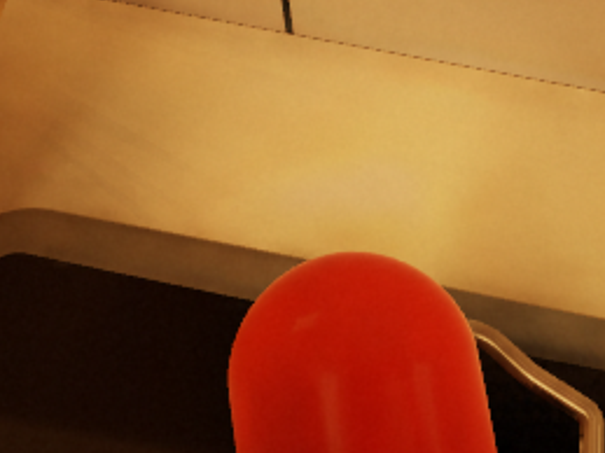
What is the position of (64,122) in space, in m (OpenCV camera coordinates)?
(-0.037, -0.016, 0.211)

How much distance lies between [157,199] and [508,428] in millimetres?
63

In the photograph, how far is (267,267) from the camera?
0.195 m

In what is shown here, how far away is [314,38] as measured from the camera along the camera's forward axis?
0.212m

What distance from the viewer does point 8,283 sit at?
0.650 ft

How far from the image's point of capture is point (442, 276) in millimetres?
197

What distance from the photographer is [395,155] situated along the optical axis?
20.5cm

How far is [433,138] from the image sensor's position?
0.205 meters

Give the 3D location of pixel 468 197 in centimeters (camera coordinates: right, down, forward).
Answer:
(2.5, -0.4, 20.1)

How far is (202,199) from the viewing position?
0.671ft

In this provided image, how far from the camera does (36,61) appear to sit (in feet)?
0.704

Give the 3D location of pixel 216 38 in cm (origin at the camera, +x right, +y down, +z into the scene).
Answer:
(-1.4, -3.0, 21.4)

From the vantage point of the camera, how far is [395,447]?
125mm

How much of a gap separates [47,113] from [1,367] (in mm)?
42
